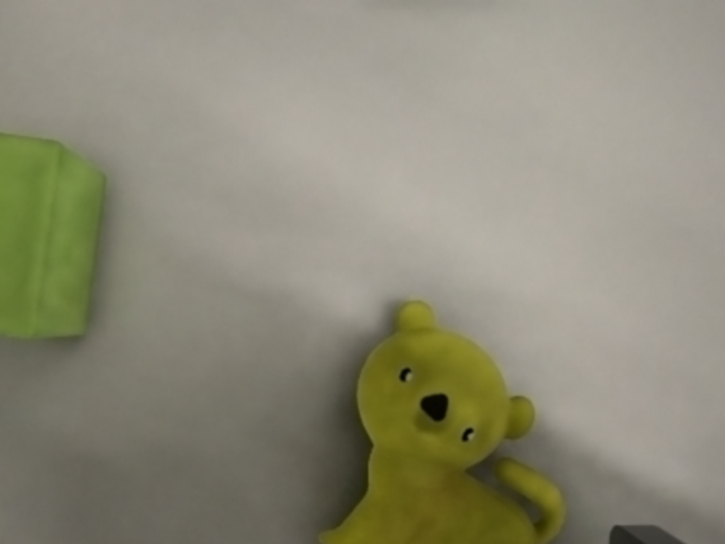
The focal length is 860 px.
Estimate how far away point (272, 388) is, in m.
0.286
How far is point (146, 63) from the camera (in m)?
0.287
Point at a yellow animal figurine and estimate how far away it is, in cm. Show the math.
Position in the image: (423, 526)
Opposite edges: (360, 416), (553, 538)
Apparent size = sqrt((553 - 360)**2 + (538 - 416)**2) = 228 px
True size ~ 7.1 cm
Distance from the camera = focal length * true size / apparent size = 860 * 7.1 / 228 = 26.8 cm
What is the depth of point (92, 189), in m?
0.272
